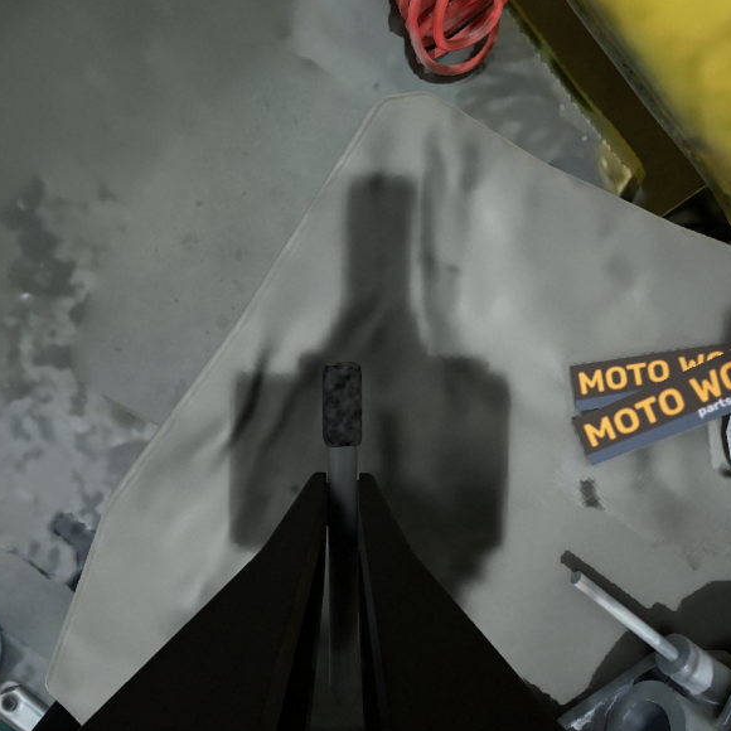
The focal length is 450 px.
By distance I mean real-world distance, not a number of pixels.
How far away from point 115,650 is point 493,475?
0.165 meters

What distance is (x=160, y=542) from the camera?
17.5 centimetres

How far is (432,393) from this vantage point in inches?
6.99

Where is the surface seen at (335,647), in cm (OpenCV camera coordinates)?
(-0.7, 6.6, 10.6)

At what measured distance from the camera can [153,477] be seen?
174mm

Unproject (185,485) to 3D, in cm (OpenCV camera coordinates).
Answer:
(-7.1, 4.8, 17.5)

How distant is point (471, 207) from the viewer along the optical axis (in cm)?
17.8

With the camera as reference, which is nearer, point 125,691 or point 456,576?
point 125,691

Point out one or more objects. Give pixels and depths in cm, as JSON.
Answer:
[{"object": "small brush", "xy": [347, 382], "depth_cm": 10.2}]

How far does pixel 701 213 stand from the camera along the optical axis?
44.3 centimetres

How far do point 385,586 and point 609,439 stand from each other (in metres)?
0.147

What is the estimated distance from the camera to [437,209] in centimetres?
17.8

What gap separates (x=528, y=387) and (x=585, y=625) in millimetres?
97

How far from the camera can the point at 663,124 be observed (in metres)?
0.405

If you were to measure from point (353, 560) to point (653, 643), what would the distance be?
131 millimetres

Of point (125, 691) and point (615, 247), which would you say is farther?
point (615, 247)

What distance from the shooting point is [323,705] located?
0.583ft
